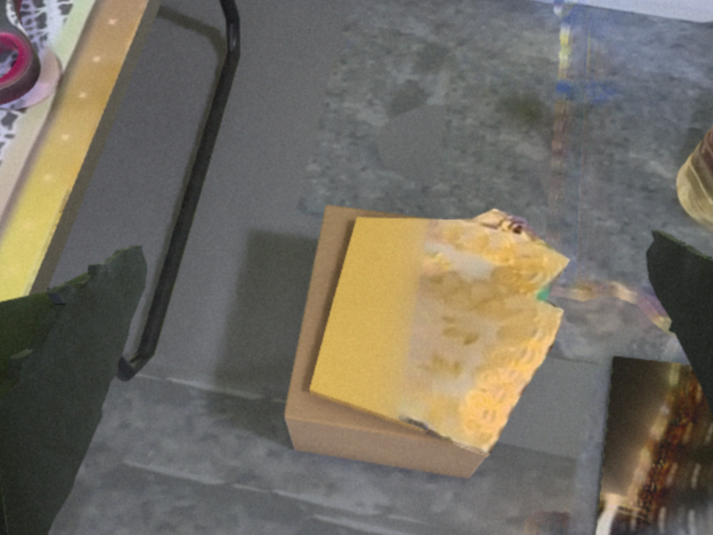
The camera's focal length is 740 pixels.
The depth of the yellow slab at (x=456, y=367) is 40.4 cm.
As far as I can tell, the surface at (x=38, y=387) is 8.4 cm from the camera.
A straight line from the yellow slab at (x=456, y=367) to the surface at (x=38, y=387) would be 33.5 cm long.
The distance from the camera to the surface at (x=206, y=254) is 53.4 cm.
Checking the surface at (x=567, y=417) against the surface at (x=322, y=74), the farther from the camera turns out to be the surface at (x=322, y=74).
Out of the surface at (x=265, y=388) and the surface at (x=307, y=66), the one further from the camera is the surface at (x=307, y=66).
